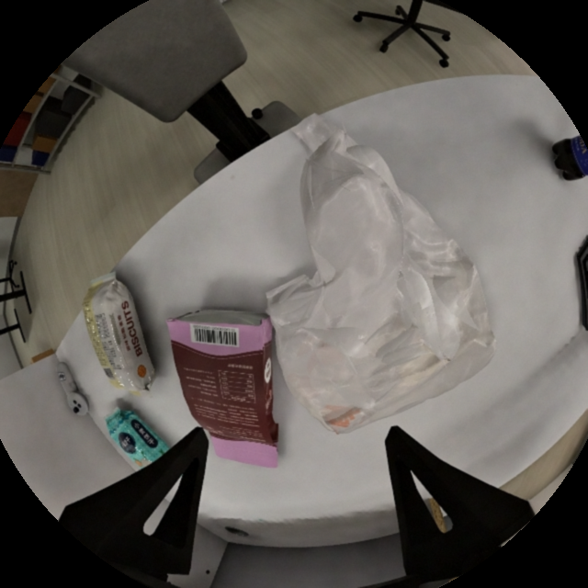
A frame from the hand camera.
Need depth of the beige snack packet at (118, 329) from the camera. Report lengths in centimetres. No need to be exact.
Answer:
About 20 cm from the camera.
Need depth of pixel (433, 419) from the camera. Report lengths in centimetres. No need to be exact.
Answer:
About 21 cm from the camera.
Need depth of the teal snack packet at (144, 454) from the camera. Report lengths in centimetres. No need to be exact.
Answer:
About 23 cm from the camera.
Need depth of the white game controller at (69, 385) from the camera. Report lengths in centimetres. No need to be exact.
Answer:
About 29 cm from the camera.
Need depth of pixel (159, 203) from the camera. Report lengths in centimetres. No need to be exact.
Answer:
About 98 cm from the camera.
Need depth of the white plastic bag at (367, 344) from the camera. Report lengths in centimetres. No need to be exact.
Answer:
About 17 cm from the camera.
